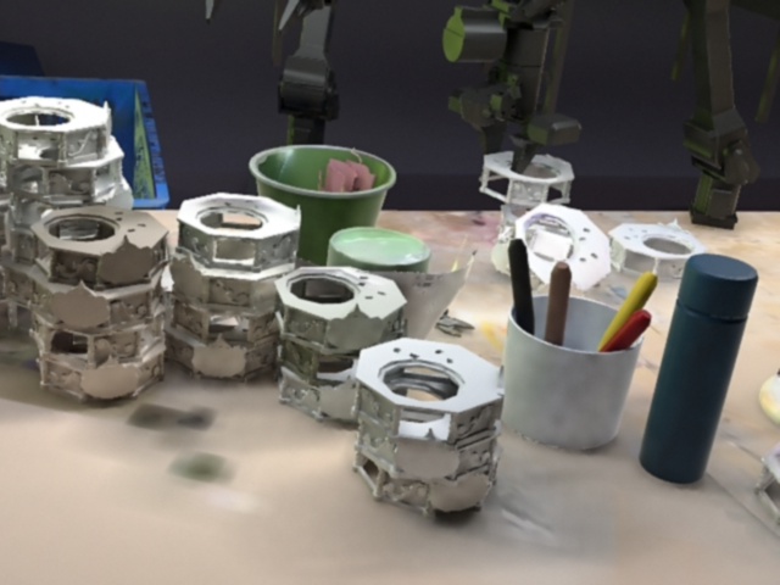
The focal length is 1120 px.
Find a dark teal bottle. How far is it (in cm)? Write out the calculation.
Pixel: (708, 300)
Opposite edges: (669, 481), (725, 256)
Size in the image = √((725 − 669)² + (481 − 256)²) = 232 px
True size ≈ 20.5 cm
Distance from the camera = focal length × true size / size in the image = 1120 × 20.5 / 232 = 99.0 cm
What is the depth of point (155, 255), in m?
1.03
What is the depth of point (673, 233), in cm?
148.6
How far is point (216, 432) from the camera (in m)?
1.01
